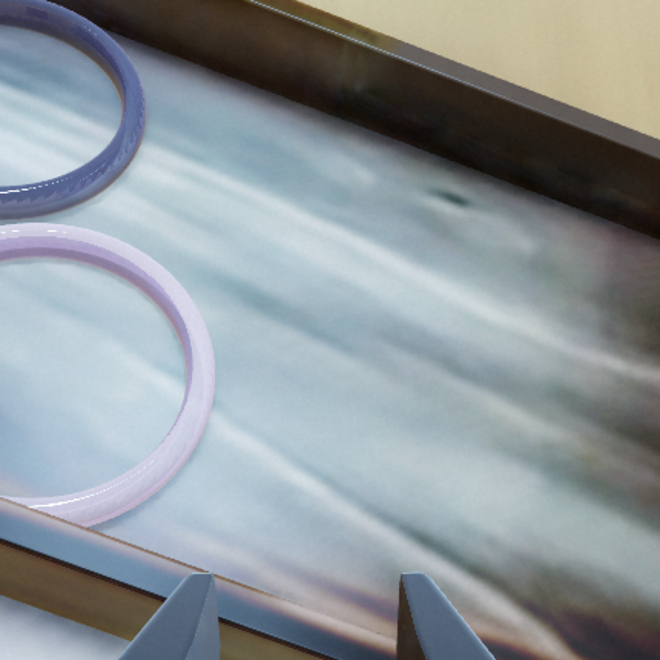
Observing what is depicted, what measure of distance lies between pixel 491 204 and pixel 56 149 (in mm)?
110

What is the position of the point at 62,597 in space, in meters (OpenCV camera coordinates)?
(-0.047, 0.047, 0.157)

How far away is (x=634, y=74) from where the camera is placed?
0.30 m

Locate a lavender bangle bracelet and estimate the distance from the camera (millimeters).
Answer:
(36,246), 196 millimeters

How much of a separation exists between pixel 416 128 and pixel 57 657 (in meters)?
0.15

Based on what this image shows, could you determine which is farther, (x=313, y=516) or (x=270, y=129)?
(x=270, y=129)

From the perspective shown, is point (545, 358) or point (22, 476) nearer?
point (22, 476)

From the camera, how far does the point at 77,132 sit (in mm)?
222

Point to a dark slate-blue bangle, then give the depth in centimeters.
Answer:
(128, 140), 21.4 centimeters

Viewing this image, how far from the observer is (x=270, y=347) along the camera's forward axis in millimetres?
202

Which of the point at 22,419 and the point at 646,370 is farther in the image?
the point at 646,370

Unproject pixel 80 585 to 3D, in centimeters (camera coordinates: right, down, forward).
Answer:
(-4.1, 4.2, 14.9)

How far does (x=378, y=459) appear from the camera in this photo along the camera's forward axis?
194 millimetres

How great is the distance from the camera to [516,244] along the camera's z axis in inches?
9.31

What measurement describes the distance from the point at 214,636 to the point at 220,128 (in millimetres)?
157

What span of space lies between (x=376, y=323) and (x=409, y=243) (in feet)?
0.09

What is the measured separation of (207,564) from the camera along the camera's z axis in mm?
173

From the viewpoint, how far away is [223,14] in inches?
9.05

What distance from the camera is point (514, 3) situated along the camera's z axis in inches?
12.00
